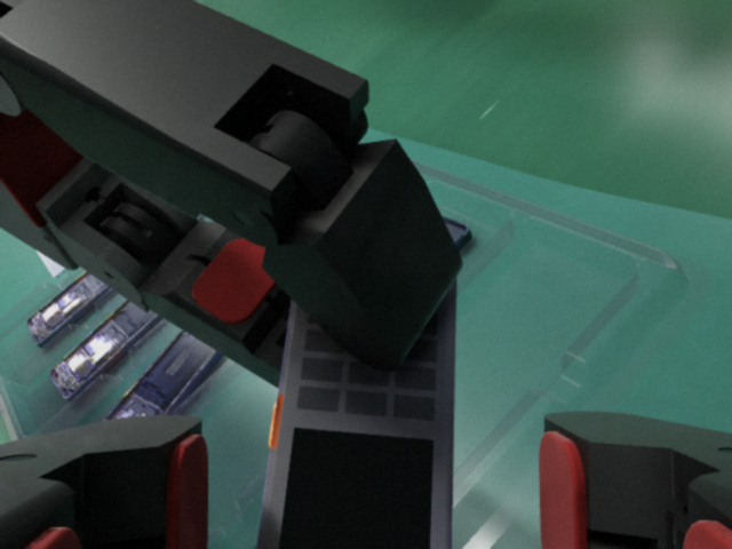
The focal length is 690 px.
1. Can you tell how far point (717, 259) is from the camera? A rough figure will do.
About 38 centimeters
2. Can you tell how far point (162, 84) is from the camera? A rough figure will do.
About 16 centimeters
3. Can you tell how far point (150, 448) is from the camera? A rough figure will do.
About 14 centimeters
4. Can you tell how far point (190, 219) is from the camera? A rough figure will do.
About 30 centimeters
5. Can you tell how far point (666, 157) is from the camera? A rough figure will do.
About 46 centimeters
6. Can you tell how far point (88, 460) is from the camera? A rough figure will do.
About 13 centimeters
